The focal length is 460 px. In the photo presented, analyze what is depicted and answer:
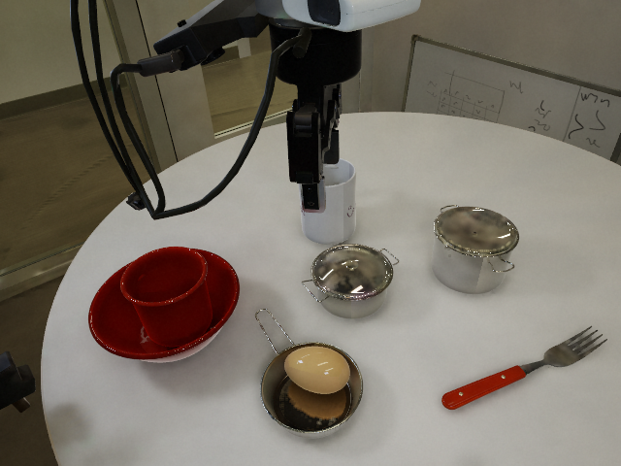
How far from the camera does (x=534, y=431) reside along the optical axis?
1.388 ft

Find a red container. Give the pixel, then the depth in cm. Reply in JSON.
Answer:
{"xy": [162, 290], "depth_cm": 55.3}

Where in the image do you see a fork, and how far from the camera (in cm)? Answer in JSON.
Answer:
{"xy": [553, 356], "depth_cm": 48.2}

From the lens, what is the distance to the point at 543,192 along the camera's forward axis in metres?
0.721

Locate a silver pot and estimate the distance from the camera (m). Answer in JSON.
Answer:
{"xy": [343, 311], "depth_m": 0.530}

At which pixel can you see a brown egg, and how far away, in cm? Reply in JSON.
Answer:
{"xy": [314, 360], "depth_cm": 44.2}

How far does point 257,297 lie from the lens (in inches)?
22.67

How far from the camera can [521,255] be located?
610 mm

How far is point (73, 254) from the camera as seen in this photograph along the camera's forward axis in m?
1.724

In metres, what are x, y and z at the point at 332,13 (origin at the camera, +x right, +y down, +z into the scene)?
(0.014, -0.141, 0.292)

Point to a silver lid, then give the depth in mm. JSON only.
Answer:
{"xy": [363, 265], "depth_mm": 540}

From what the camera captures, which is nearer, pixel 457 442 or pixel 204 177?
pixel 457 442

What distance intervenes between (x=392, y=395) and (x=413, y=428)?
38 millimetres

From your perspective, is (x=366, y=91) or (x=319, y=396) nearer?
(x=319, y=396)

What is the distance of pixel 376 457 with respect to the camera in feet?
1.352

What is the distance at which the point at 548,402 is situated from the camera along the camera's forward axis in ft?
1.459

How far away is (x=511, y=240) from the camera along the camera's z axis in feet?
1.742

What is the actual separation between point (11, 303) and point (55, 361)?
4.364 ft

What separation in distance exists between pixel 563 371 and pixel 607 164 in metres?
0.469

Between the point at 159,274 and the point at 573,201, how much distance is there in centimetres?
61.1

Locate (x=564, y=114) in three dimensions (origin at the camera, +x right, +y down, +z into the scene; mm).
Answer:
(818, -383, 1473)

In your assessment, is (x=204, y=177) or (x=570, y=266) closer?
(x=570, y=266)
